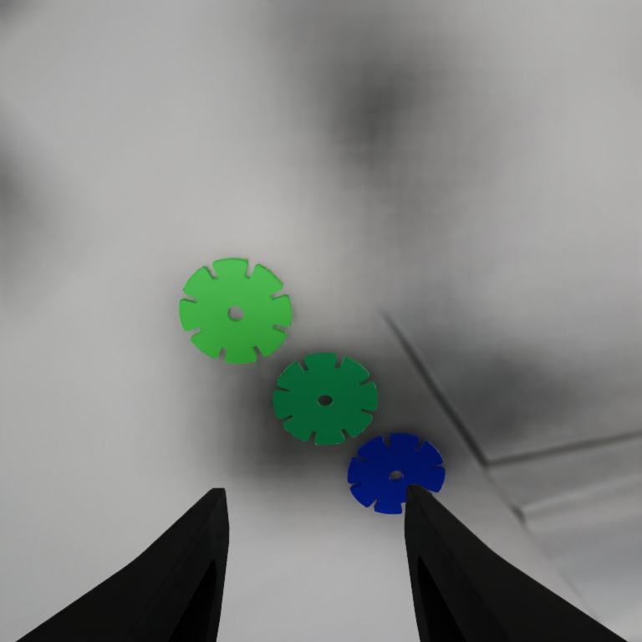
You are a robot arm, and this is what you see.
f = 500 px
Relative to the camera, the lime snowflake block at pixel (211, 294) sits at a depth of 14.4 centimeters.
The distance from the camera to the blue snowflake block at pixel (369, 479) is 16.9 centimeters.
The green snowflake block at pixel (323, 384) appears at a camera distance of 15.5 centimeters.
